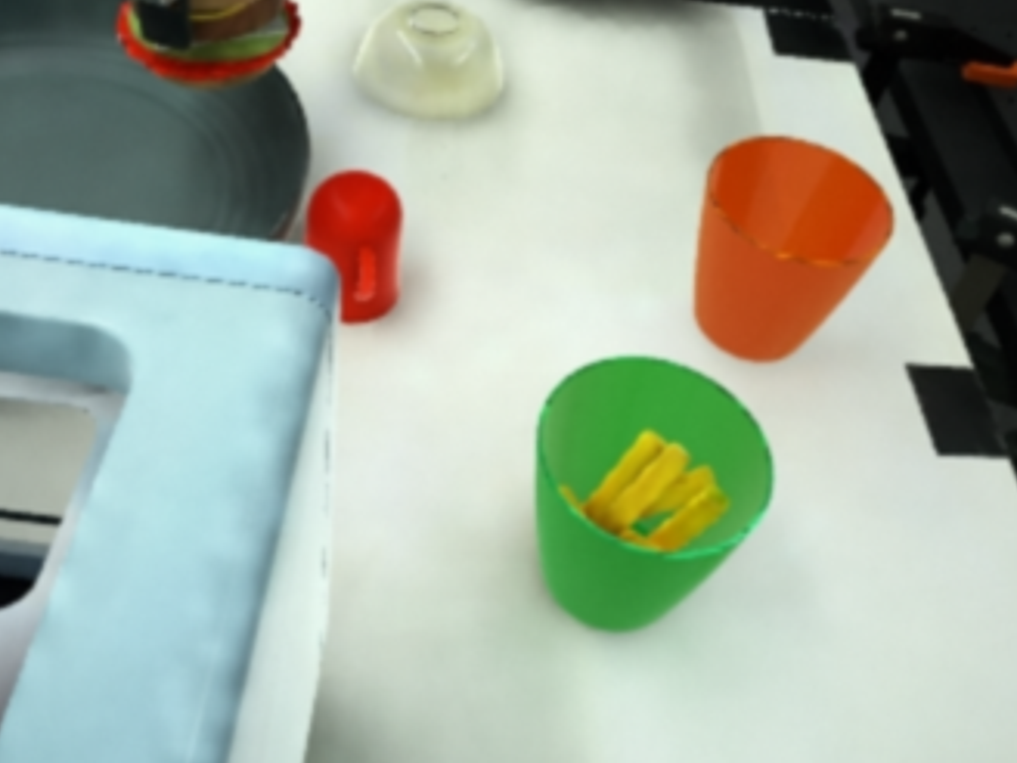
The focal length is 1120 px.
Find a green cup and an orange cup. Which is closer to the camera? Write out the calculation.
Green cup: at (581, 448), depth ≈ 41.1 cm
Orange cup: at (751, 296), depth ≈ 46.2 cm
Comparison: 41.1 < 46.2
Closer: green cup
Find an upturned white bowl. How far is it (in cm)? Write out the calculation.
Location: (401, 57)
Edges: (356, 60), (498, 60)
Size in the image = 498 − 356 = 142 px
Actual size ≈ 7.6 cm
Depth = focal length × actual size / size in the image = 1120 × 7.6 / 142 = 59.9 cm
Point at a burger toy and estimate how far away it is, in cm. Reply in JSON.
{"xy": [249, 38], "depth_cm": 48.3}
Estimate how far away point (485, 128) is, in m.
0.60
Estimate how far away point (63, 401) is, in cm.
22.3
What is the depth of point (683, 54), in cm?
67.2
